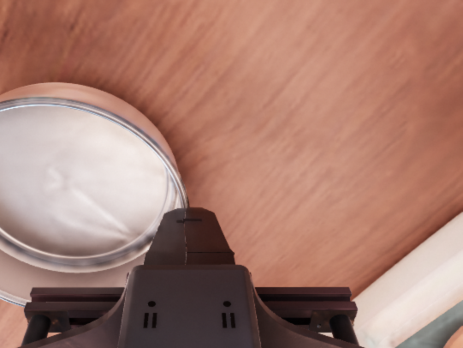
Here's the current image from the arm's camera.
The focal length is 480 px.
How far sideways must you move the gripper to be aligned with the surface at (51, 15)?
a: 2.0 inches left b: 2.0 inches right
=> a
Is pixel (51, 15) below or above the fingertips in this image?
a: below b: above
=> b
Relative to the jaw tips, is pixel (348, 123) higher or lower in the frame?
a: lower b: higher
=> b
